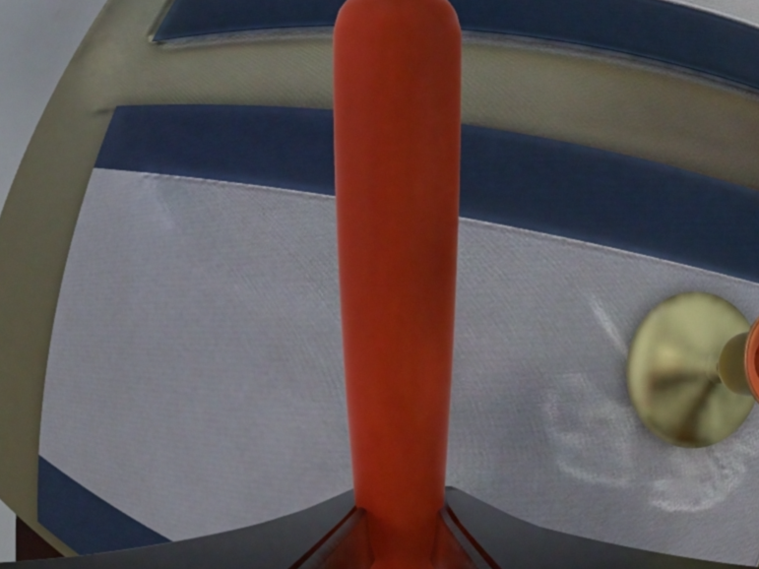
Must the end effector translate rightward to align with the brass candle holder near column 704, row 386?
yes

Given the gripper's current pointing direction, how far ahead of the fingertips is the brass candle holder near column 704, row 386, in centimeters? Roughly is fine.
9 centimeters

